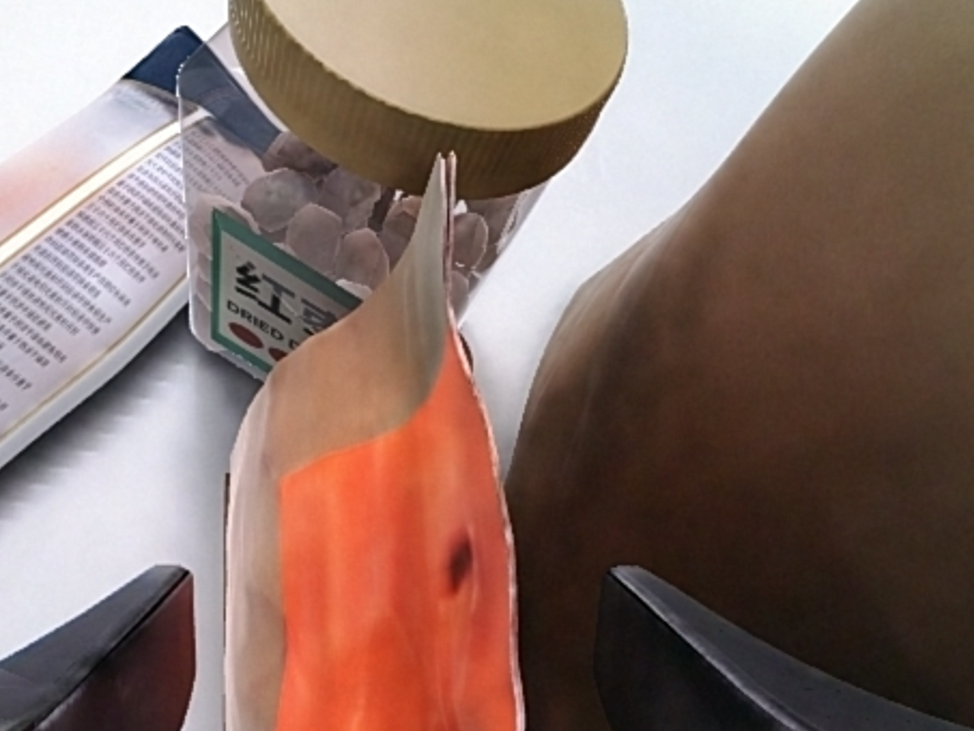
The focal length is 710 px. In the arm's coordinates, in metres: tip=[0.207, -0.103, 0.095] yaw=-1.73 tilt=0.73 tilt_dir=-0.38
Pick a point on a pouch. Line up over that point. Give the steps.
Pouch: at (381, 590)
Going straight down, the gripper lands at: (397, 621)
Offset right in the picture: about -0.003 m
Offset up in the picture: about 0.006 m
Picture right, in the arm's axes = (cos(yaw), sin(yaw)) = (cos(-1.73), sin(-1.73)) = (-0.159, -0.987)
Picture up, in the arm's axes = (-sin(yaw), cos(yaw)) = (0.987, -0.159)
Move = offset right * picture right + offset up * picture up = -0.003 * (-0.159, -0.987) + 0.006 * (0.987, -0.159) = (0.006, 0.002) m
New position = tip + move = (0.207, -0.103) + (0.006, 0.002) = (0.213, -0.101) m
Length of the move = sqrt(0.006^2 + 0.002^2) = 0.006 m
Lined up already (within 0.02 m)? 0.006 < 0.02, so yes
